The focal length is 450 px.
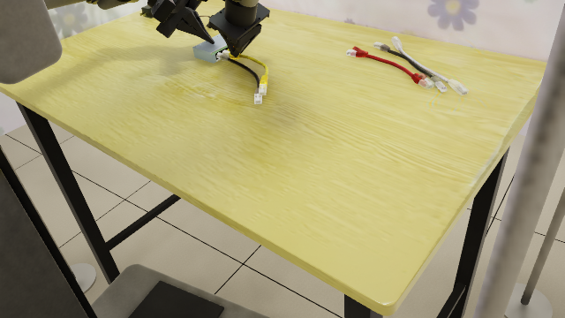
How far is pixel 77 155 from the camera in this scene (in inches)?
79.23

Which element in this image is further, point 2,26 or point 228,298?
point 228,298

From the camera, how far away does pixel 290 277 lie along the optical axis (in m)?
1.380

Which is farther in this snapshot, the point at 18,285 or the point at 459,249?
the point at 459,249

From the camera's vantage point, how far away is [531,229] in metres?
0.274

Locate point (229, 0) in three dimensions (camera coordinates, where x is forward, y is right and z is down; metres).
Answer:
(0.763, -0.091, -0.269)

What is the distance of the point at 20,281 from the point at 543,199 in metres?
0.637

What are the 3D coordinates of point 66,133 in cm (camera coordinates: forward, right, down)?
(217.2, -104.4, -12.2)

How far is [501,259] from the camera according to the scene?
29.5cm

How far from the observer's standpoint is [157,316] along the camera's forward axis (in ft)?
3.489

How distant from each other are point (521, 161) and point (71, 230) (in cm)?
166.2

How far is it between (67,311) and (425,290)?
0.974 meters

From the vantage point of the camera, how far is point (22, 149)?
2092 mm

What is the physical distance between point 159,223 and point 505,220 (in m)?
1.476

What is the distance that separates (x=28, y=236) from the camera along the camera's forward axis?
2.003 feet

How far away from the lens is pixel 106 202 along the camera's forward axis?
1.738 metres

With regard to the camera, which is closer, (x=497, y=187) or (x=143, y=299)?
(x=497, y=187)

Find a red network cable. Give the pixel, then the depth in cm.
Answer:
(372, 57), 85.6 cm
